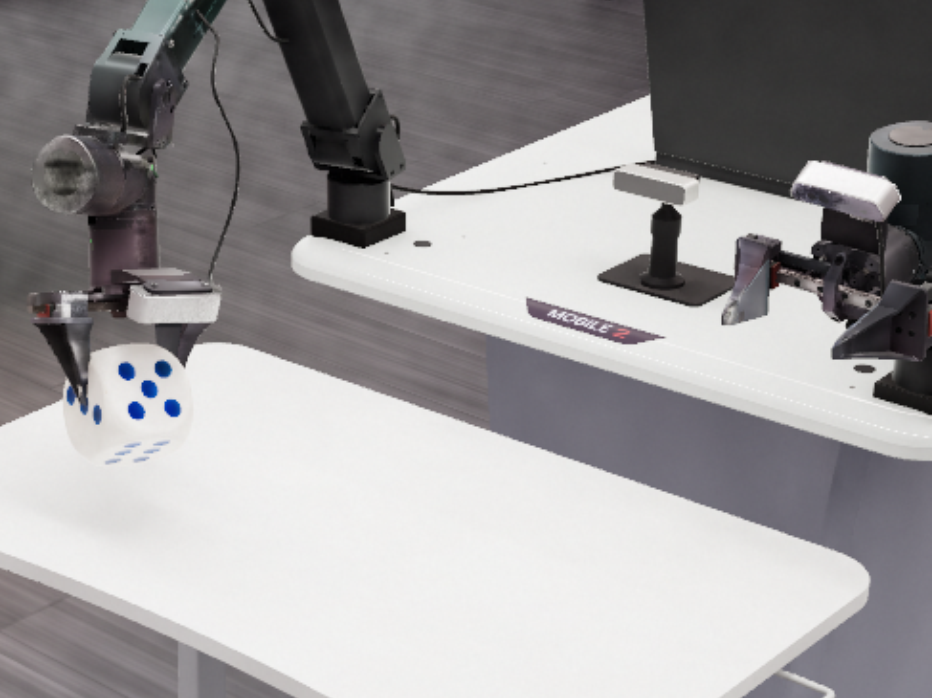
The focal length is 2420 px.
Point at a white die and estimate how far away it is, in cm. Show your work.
Location: (134, 394)
Opposite edges: (63, 405), (192, 405)
Apparent size = 192 - 63 = 129 px
True size ≈ 10.9 cm
Distance = focal length * true size / apparent size = 2420 * 10.9 / 129 = 204.5 cm
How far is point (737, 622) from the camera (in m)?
1.839
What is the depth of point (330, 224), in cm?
234.6
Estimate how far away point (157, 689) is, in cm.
302.9
